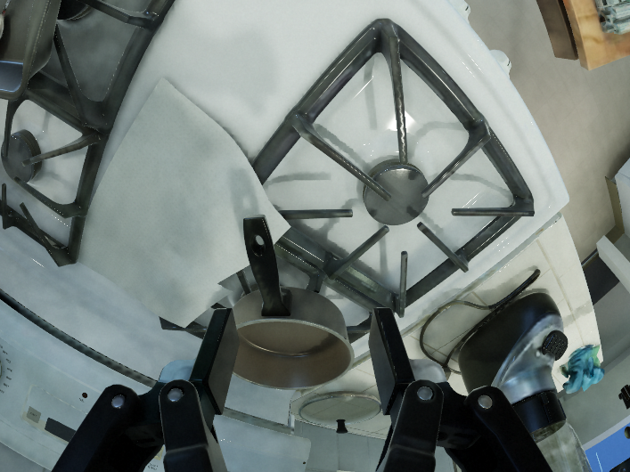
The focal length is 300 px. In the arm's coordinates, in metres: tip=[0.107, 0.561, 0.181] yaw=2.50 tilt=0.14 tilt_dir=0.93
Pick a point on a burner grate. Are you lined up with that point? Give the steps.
Burner grate: pixel (380, 32)
Where the gripper would land: (306, 151)
Offset right in the picture ≈ 0.056 m
Offset up in the picture ≈ 0.118 m
Picture right, in the arm's axes = (cos(yaw), sin(yaw)) = (cos(2.50), sin(2.50)) = (-0.801, 0.598)
Picture up, in the arm's axes = (-sin(yaw), cos(yaw)) = (-0.598, -0.801)
Move = offset right × picture right + offset up × picture up = 0.056 × (-0.801, 0.598) + 0.118 × (-0.598, -0.801) = (-0.115, -0.061) m
Target = tip + move = (0.107, 0.561) + (-0.115, -0.061) = (-0.008, 0.500) m
Length of the move = √((-0.115)² + (-0.061)²) = 0.130 m
Lined up (within 0.02 m)? 0.130 ≥ 0.02, so no
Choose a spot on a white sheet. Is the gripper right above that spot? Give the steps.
White sheet: pixel (173, 223)
Where the gripper would land: (306, 151)
Offset right in the picture ≈ -0.142 m
Offset up in the picture ≈ -0.061 m
Picture right, in the arm's axes = (cos(yaw), sin(yaw)) = (cos(2.50), sin(2.50)) = (-0.801, 0.598)
Picture up, in the arm's axes = (-sin(yaw), cos(yaw)) = (-0.598, -0.801)
Move = offset right × picture right + offset up × picture up = -0.142 × (-0.801, 0.598) + (-0.061) × (-0.598, -0.801) = (0.150, -0.036) m
Target = tip + move = (0.107, 0.561) + (0.150, -0.036) = (0.257, 0.525) m
Length of the move = √(0.150² + (-0.036)²) = 0.154 m
Lined up (within 0.02 m)? 0.154 ≥ 0.02, so no
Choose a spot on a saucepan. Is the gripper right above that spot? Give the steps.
Saucepan: pixel (276, 345)
Where the gripper would land: (306, 151)
Offset right in the picture ≈ -0.041 m
Offset up in the picture ≈ -0.249 m
Picture right, in the arm's axes = (cos(yaw), sin(yaw)) = (cos(2.50), sin(2.50)) = (-0.801, 0.598)
Picture up, in the arm's axes = (-sin(yaw), cos(yaw)) = (-0.598, -0.801)
Move = offset right × picture right + offset up × picture up = -0.041 × (-0.801, 0.598) + (-0.249) × (-0.598, -0.801) = (0.182, 0.175) m
Target = tip + move = (0.107, 0.561) + (0.182, 0.175) = (0.289, 0.736) m
Length of the move = √(0.182² + 0.175²) = 0.252 m
Lined up (within 0.02 m)? 0.252 ≥ 0.02, so no
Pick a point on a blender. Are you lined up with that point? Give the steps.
Blender: pixel (526, 361)
Where the gripper would land: (306, 151)
Offset right in the picture ≈ 0.304 m
Offset up in the picture ≈ -0.217 m
Picture right, in the arm's axes = (cos(yaw), sin(yaw)) = (cos(2.50), sin(2.50)) = (-0.801, 0.598)
Picture up, in the arm's axes = (-sin(yaw), cos(yaw)) = (-0.598, -0.801)
Move = offset right × picture right + offset up × picture up = 0.304 × (-0.801, 0.598) + (-0.217) × (-0.598, -0.801) = (-0.114, 0.356) m
Target = tip + move = (0.107, 0.561) + (-0.114, 0.356) = (-0.007, 0.917) m
Length of the move = √((-0.114)² + 0.356²) = 0.374 m
Lined up (within 0.02 m)? 0.374 ≥ 0.02, so no
